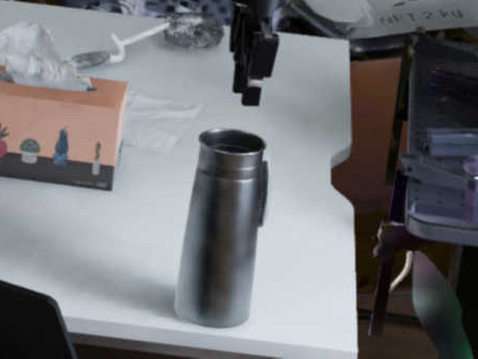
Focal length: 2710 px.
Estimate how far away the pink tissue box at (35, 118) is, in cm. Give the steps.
Actual size ≈ 14.1 cm
Opposite edges: (27, 179), (41, 78)
Apparent size = √((41 - 27)² + (179 - 78)²) = 102 px
Distance = focal length × actual size / apparent size = 2710 × 14.1 / 102 = 374.6 cm
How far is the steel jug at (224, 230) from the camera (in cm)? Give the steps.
Actual size ≈ 24.6 cm
Opposite edges: (210, 328), (240, 130)
Apparent size = √((240 - 210)² + (328 - 130)²) = 200 px
Distance = focal length × actual size / apparent size = 2710 × 24.6 / 200 = 333.3 cm
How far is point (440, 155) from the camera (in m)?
3.73
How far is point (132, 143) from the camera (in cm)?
390.3
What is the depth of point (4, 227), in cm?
358.0
